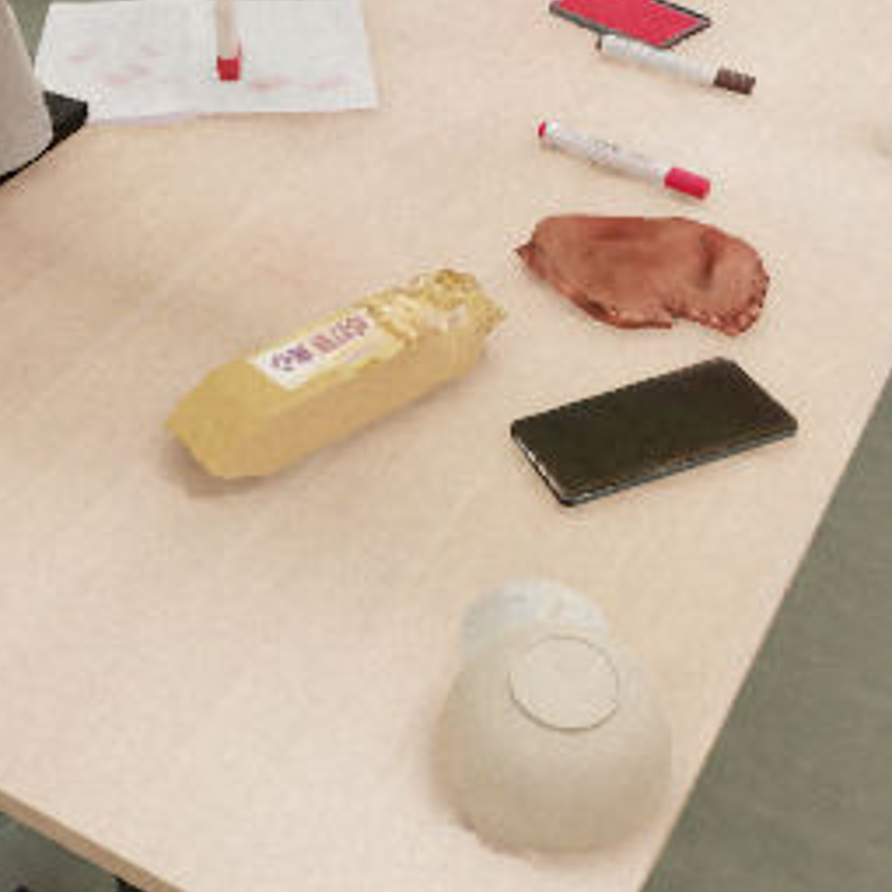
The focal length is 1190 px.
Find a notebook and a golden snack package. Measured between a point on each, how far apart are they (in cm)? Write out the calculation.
Notebook: pixel (148, 47), depth ≈ 106.7 cm
Golden snack package: pixel (341, 376), depth ≈ 70.1 cm
Gap in the image plane ≈ 38.8 cm
Depth gap = 106.7 - 70.1 = 36.6 cm
Straight-line distance = √(gap in the image plane² + depth gap²) = √(38.8² + 36.6²) = 53.3 cm
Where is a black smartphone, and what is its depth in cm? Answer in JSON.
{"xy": [715, 404], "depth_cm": 73.9}
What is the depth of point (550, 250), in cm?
82.8
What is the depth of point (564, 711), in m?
0.528
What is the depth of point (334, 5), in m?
1.134
